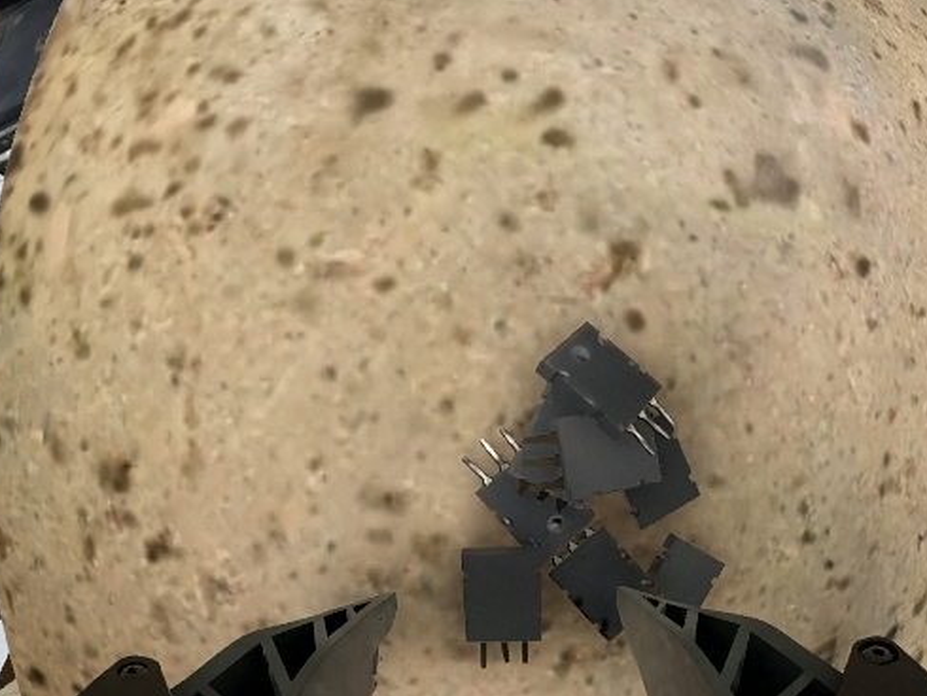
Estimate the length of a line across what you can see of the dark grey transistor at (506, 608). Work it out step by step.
Actual size ≈ 1.9 cm
Edge pixels: (463, 608), (541, 608)
Size in pixels = 541 - 463 = 78 px
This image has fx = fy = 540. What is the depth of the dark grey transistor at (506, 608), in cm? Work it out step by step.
Distance from the camera = focal length * actual size / size in pixels = 540 * 1.9 / 78 = 13.2 cm
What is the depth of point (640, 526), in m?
0.14
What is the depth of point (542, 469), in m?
0.12
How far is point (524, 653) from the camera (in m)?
0.13
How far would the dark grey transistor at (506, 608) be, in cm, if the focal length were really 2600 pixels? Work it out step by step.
Distance from the camera = focal length * actual size / size in pixels = 2600 * 1.9 / 78 = 63.3 cm
